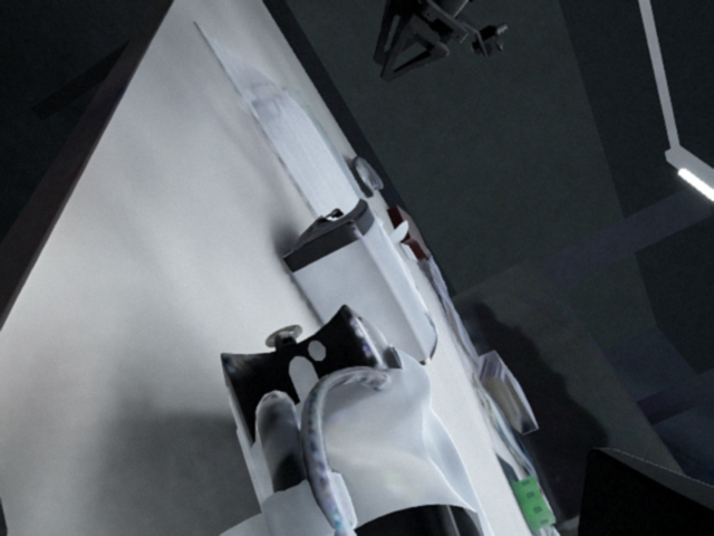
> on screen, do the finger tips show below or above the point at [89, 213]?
below
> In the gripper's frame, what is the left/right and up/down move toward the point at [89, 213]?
left by 159 millimeters, down by 24 millimeters
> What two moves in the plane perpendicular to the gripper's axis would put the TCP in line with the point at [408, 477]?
right by 31 millimeters, down by 110 millimeters
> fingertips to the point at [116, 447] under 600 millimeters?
yep
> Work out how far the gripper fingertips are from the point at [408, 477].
190 millimeters
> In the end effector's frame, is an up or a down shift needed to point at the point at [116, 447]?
down
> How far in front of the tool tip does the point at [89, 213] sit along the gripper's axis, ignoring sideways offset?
296 millimeters
